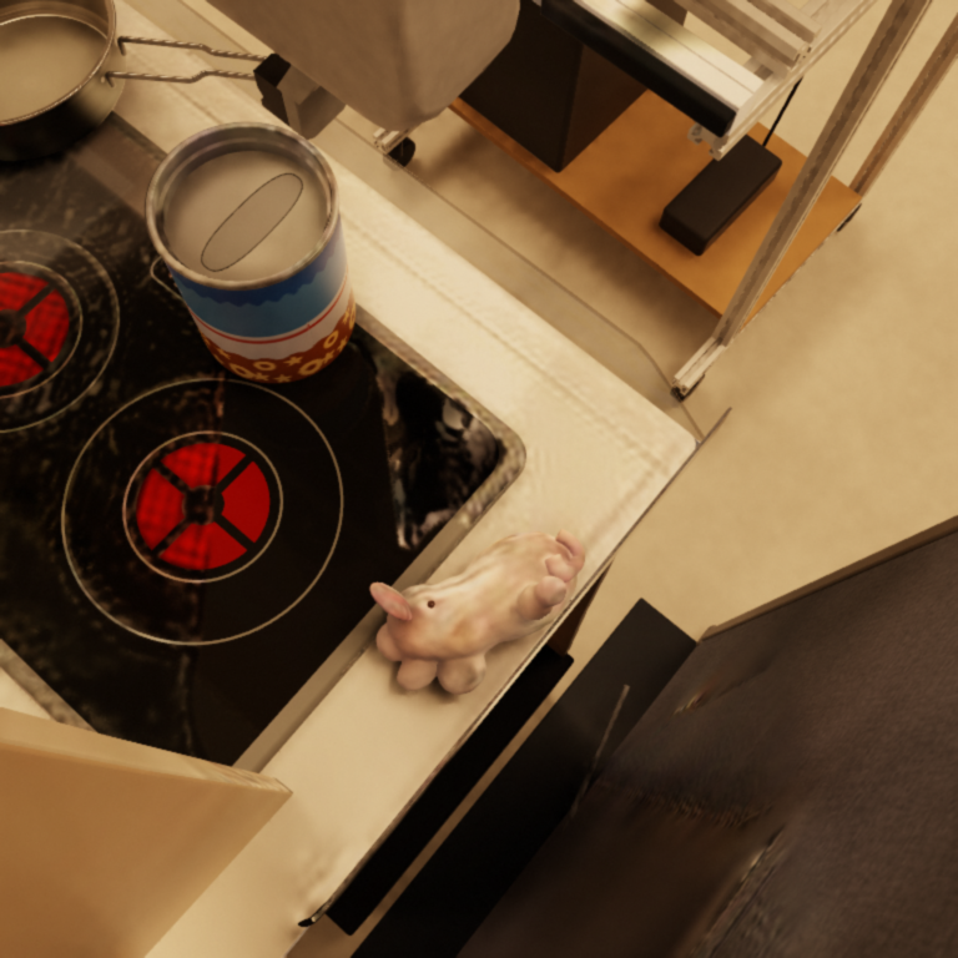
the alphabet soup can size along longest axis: 9.9 cm
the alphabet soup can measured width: 6.2 cm
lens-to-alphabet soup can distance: 36.6 cm
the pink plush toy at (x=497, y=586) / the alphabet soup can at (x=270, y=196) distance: 15.9 cm
